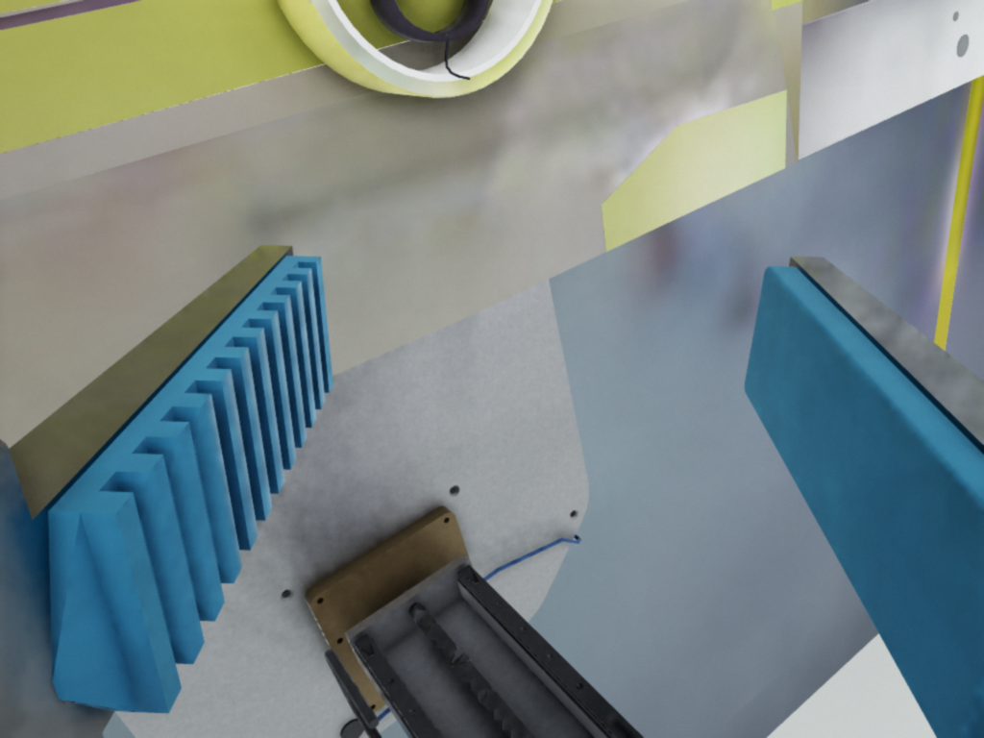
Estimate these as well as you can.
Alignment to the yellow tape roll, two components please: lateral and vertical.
left: 57 mm, up: 26 mm
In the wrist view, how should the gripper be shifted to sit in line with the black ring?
left: 21 mm, up: 25 mm
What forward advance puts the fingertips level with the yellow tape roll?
~138 mm
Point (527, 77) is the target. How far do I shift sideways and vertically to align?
left: 1 mm, up: 9 mm
